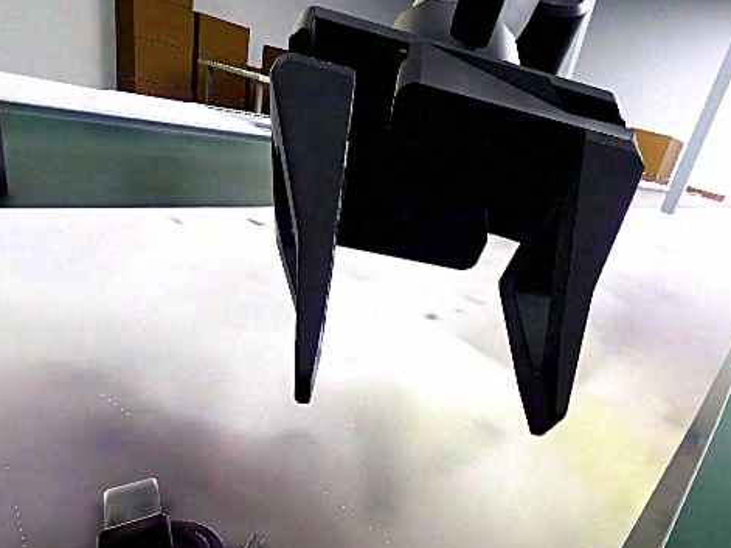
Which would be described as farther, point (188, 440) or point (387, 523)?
point (188, 440)

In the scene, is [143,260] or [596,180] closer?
[596,180]

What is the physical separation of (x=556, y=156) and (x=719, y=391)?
0.240 m

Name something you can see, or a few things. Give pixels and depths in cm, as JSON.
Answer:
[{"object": "black cord", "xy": [146, 533], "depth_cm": 12.2}]

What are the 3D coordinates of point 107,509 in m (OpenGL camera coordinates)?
(-0.062, -0.061, -0.130)

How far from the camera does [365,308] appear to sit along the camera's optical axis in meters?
0.296

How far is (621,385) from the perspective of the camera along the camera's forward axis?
0.830ft

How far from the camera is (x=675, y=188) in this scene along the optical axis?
1373 mm

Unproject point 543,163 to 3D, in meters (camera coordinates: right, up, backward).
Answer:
(0.055, 0.032, -0.139)

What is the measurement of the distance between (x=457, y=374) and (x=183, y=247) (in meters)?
0.200

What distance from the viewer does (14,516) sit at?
0.441 feet

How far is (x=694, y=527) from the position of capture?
1.140 m

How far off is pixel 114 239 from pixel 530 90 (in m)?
0.273

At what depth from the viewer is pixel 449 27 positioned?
0.539 feet

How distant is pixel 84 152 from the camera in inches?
22.04

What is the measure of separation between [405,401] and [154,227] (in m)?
0.237

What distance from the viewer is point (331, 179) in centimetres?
11.6

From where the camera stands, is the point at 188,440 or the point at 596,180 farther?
the point at 188,440
